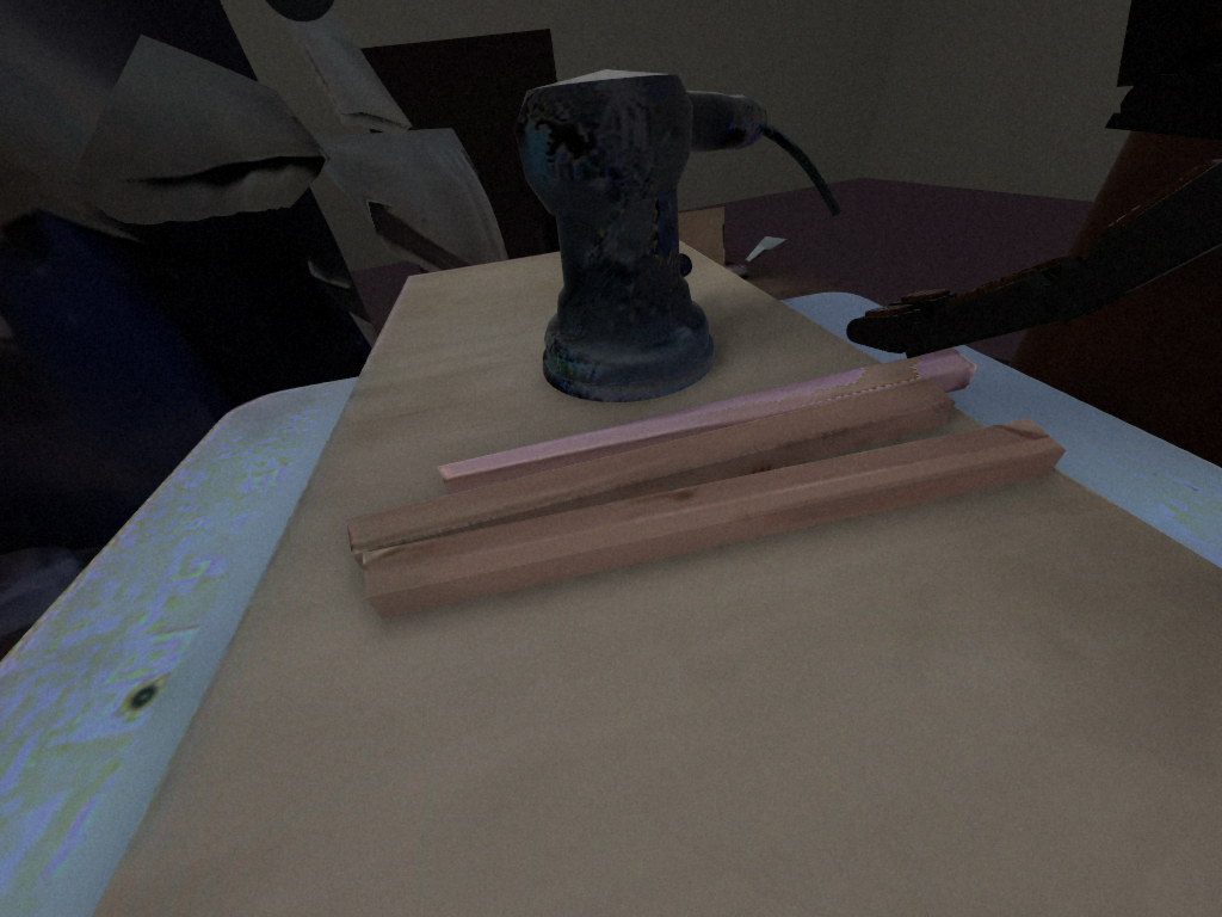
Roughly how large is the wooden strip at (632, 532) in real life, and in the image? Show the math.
Actual span ≈ 27.3 cm
Opposite edges: (365, 587), (1060, 445)
Span in the image = √((1060 - 365)² + (587 - 445)²) = 709 px
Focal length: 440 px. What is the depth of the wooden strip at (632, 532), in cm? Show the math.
Depth = focal length · actual span / span in the image = 440 · 27.3 / 709 = 16.9 cm
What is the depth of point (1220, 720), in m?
0.111
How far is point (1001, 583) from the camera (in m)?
0.146
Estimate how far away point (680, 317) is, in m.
0.257
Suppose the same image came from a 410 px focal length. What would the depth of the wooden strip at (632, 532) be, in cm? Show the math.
Depth = focal length · actual span / span in the image = 410 · 27.3 / 709 = 15.8 cm
